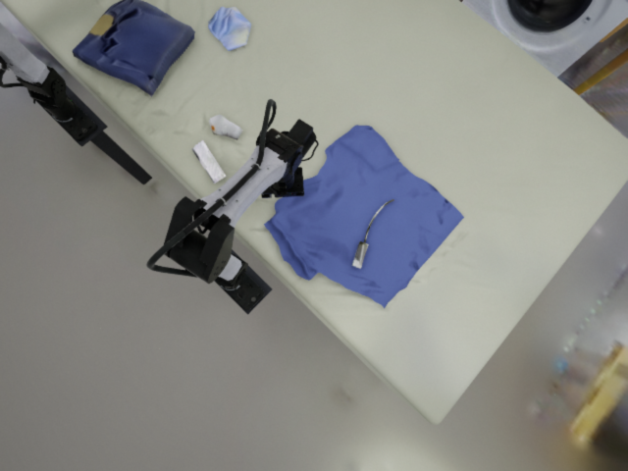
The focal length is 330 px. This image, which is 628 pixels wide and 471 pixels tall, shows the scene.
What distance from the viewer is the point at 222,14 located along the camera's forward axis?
1.098 meters

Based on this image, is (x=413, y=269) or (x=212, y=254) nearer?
(x=212, y=254)

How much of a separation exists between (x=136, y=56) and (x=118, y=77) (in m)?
0.085

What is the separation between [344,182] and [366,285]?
1.011 ft

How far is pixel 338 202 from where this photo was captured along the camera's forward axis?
0.980 metres

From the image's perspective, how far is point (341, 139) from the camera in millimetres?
1033

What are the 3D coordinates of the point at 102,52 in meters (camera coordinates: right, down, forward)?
(-0.635, -0.550, 1.003)

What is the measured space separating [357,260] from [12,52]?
0.966 m

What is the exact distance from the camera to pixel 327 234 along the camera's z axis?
96.5cm

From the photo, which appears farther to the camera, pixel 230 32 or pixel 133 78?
pixel 230 32

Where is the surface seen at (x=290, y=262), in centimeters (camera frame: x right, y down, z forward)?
(-6.5, 7.6, 93.9)

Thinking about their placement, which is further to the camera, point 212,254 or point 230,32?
point 230,32

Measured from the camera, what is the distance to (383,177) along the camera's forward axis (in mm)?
1016

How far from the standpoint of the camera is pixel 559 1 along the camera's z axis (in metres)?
1.368

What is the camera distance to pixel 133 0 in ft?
3.435

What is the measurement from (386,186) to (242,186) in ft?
1.899

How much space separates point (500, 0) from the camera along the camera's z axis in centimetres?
152.6
